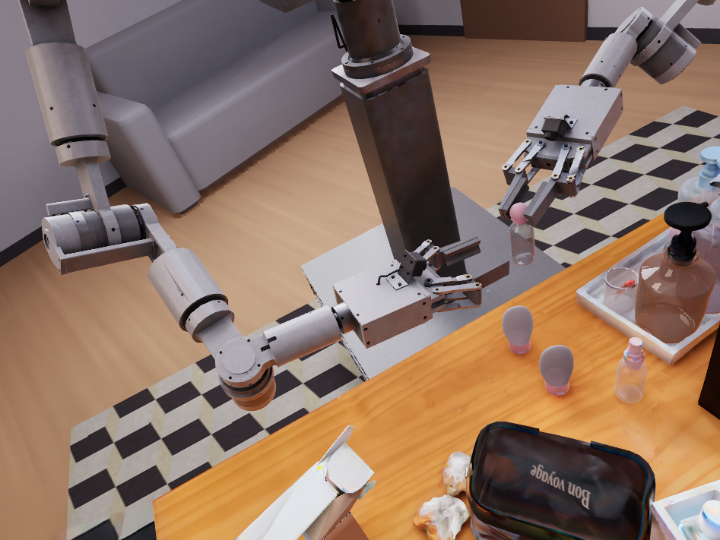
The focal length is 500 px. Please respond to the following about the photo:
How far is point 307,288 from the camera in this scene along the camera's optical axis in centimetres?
215.9

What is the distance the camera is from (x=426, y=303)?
1.999 feet

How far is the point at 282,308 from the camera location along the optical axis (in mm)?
2107

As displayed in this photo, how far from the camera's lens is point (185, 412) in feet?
5.99

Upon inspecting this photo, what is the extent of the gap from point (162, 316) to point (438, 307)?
195.6cm

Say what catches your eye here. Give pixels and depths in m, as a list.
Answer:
- brown cardboard box (333, 529): 0.503 m
- brown pump bottle (683, 304): 0.616 m
- clear bottle (524, 236): 0.670 m
- black zippered pouch (564, 492): 0.506 m

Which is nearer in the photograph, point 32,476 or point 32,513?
point 32,513

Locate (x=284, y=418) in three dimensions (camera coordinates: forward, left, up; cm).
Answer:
(169.0, 25.4, -50.1)

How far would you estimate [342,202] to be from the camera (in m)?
2.58

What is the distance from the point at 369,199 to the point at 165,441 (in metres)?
1.44

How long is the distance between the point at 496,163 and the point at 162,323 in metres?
1.74

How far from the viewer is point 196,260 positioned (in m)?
0.69

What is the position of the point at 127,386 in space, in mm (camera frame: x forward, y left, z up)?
(2016, 944, -475)

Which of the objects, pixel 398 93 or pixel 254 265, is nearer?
pixel 398 93

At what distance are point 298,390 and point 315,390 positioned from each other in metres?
0.07

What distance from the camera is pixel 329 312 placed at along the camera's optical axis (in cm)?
60.3

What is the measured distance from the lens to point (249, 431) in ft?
5.54

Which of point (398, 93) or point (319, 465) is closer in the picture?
point (319, 465)
